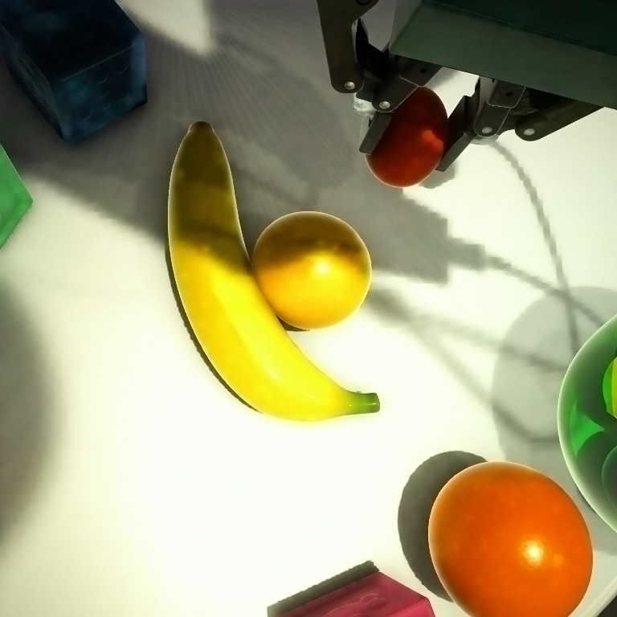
The orange fruit at column 537, row 546 lies at roughly 0.217 meters from the camera.
The z-distance from the camera to the yellow banana at column 269, row 379 is 0.251 meters.
The camera is separated from the surface at column 548, row 112 by 0.234 meters.
